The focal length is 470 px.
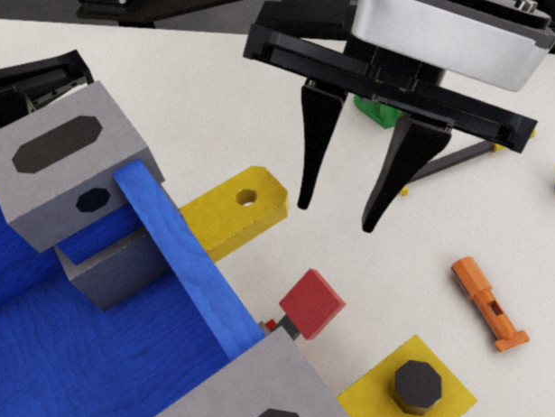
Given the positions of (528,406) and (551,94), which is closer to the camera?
(528,406)

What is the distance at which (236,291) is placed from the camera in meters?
0.411

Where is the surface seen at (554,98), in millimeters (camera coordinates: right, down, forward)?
(304, -120, 510)

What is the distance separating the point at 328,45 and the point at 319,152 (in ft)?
1.261

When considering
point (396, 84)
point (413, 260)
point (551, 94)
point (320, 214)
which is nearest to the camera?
point (396, 84)

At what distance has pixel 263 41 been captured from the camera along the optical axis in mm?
259

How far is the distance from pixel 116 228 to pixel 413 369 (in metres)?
0.167

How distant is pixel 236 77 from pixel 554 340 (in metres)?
0.437

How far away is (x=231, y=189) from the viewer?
0.336 meters

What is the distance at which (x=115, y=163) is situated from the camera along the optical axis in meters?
0.206

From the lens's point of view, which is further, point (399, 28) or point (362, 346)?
point (362, 346)

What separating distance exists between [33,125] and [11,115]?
0.096 metres

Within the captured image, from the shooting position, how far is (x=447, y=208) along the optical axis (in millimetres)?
441

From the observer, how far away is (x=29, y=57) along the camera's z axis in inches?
25.59

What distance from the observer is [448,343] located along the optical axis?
36.7 cm

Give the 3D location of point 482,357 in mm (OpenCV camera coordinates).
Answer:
(158, 115, 359)

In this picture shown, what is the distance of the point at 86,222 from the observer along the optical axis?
0.218 meters
